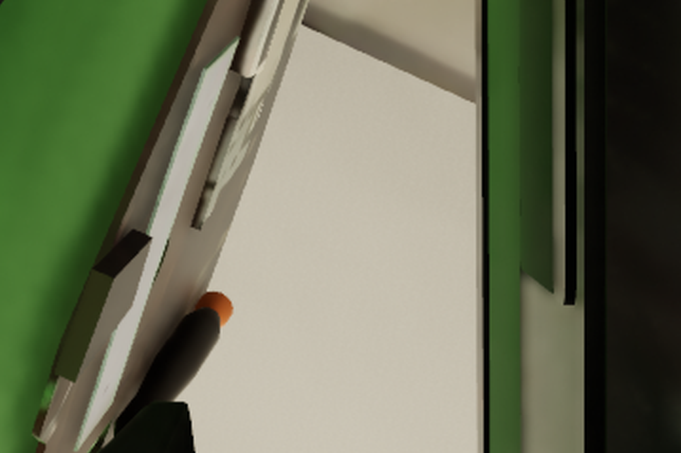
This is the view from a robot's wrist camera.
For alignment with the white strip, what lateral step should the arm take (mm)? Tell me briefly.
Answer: For the white strip: 61 mm left.
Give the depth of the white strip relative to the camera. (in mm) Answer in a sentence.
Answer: The camera is 311 mm from the white strip.
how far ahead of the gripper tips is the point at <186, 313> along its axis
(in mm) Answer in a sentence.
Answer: It's 263 mm.
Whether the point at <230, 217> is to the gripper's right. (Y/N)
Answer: N
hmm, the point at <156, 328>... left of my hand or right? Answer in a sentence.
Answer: It's left for the point at <156, 328>.
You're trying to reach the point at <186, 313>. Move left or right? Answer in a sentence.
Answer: The answer is left.
